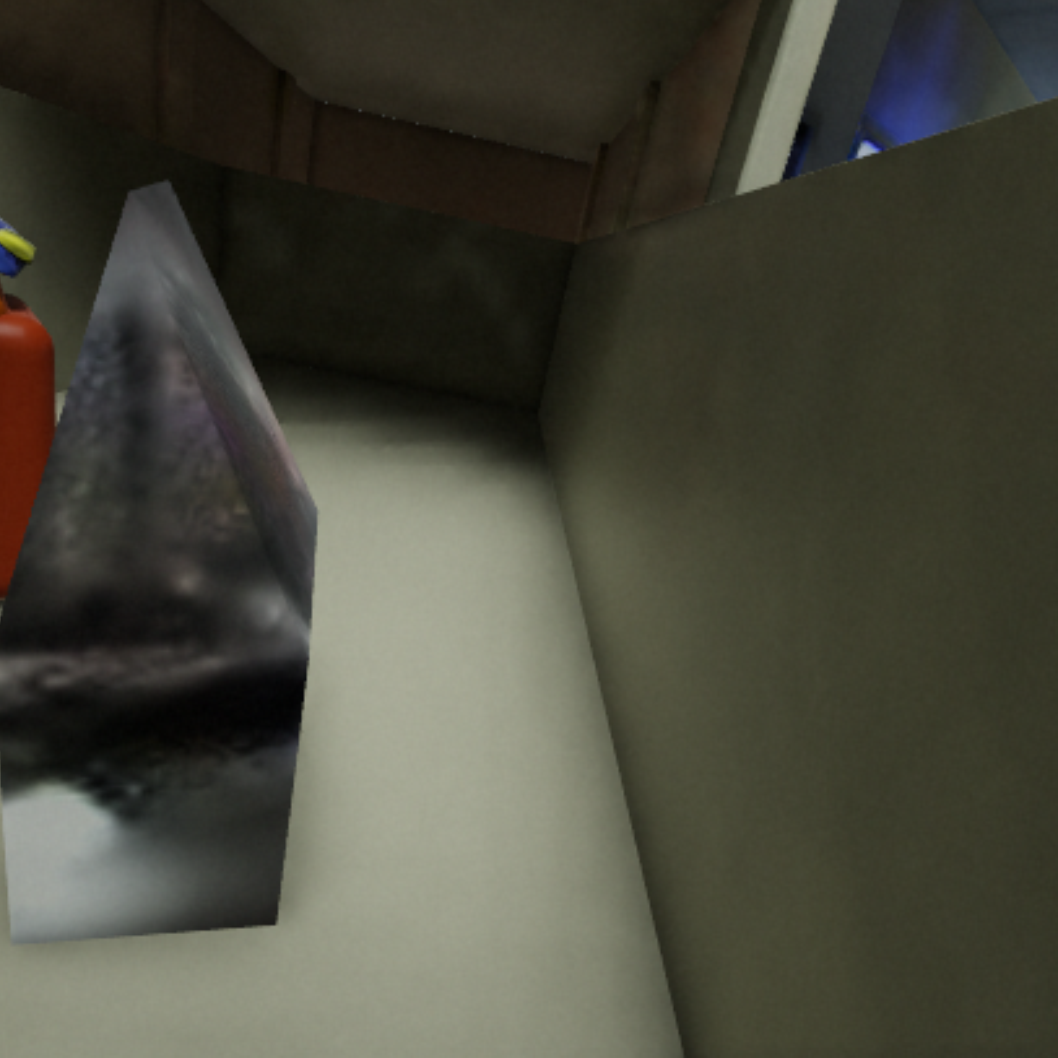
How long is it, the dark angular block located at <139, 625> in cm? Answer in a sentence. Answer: My estimate is 15.0cm.
